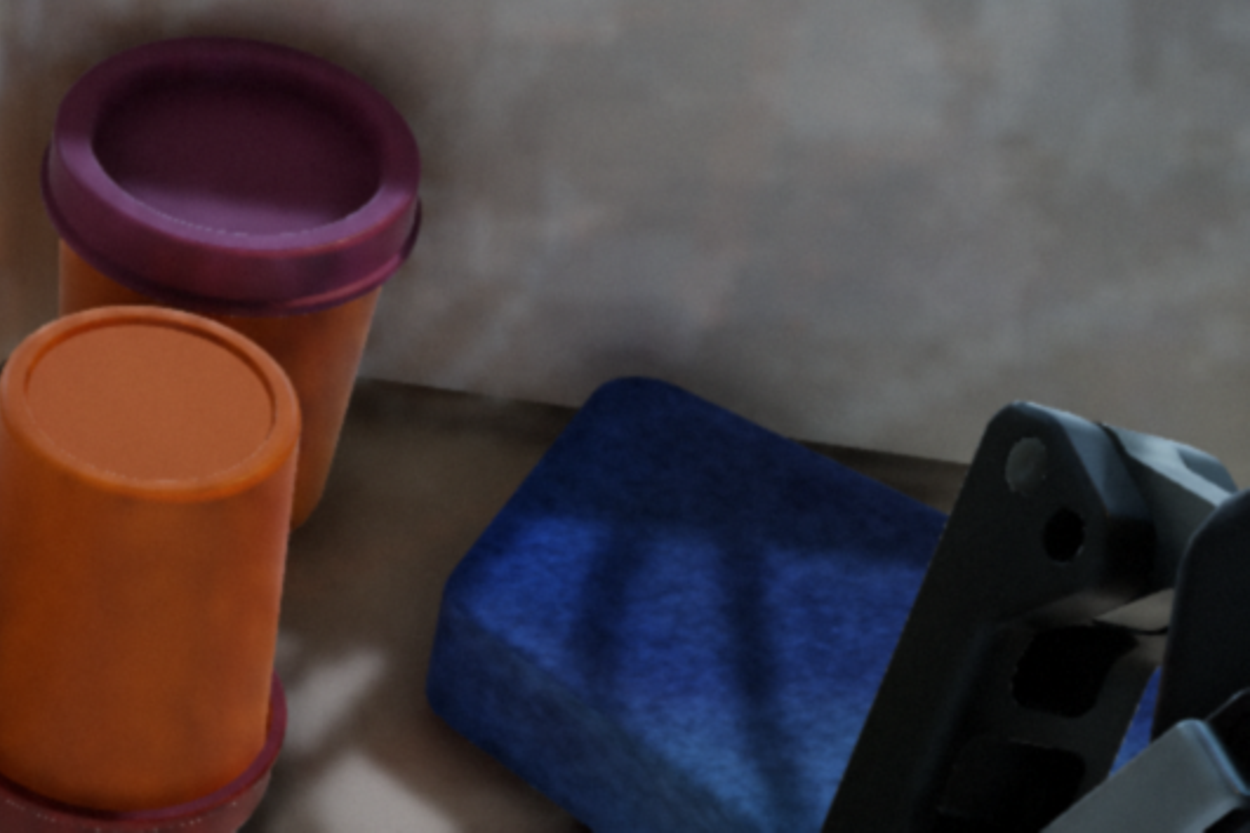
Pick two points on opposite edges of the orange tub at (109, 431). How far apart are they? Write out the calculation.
Real size ≈ 6.1 cm
Opposite edges: (97, 809), (155, 307)
Size in pixels = √((155 − 97)² + (809 − 307)²) = 505 px
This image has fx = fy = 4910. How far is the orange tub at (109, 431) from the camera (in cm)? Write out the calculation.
Distance from the camera = focal length × real size / size in pixels = 4910 × 6.1 / 505 = 59.3 cm
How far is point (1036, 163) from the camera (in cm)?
64.7
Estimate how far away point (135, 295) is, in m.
0.617
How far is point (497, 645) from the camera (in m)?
0.611
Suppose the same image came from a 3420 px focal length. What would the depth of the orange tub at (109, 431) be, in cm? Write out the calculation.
Distance from the camera = focal length × real size / size in pixels = 3420 × 6.1 / 505 = 41.3 cm
